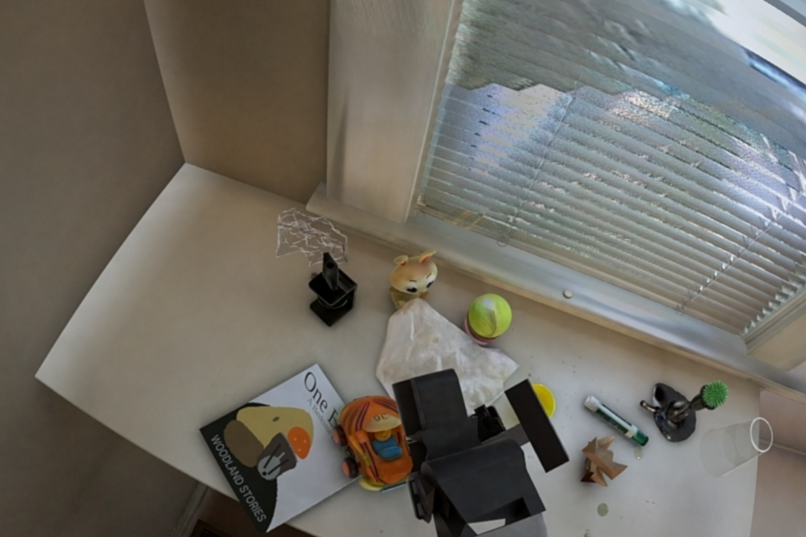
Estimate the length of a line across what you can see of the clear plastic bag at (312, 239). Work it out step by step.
Actual size ≈ 10.8 cm
Endpoints: (278, 230), (348, 250)
Apparent size = √((348 − 278)² + (250 − 230)²) = 73 px
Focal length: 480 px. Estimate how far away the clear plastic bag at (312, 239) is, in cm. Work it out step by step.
Distance from the camera = focal length × actual size / apparent size = 480 × 10.8 / 73 = 71.0 cm
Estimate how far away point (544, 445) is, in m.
0.400
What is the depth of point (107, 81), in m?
0.578
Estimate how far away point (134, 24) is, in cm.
58.1
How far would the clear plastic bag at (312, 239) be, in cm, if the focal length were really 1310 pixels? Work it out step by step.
Distance from the camera = focal length × actual size / apparent size = 1310 × 10.8 / 73 = 193.8 cm
